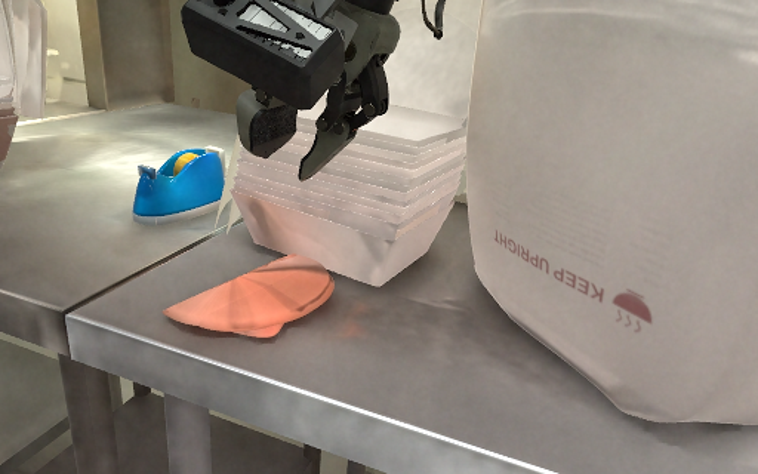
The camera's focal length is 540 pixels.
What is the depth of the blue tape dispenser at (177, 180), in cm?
62.1
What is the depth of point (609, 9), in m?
0.302
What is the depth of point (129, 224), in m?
0.563
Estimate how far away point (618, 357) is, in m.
0.345
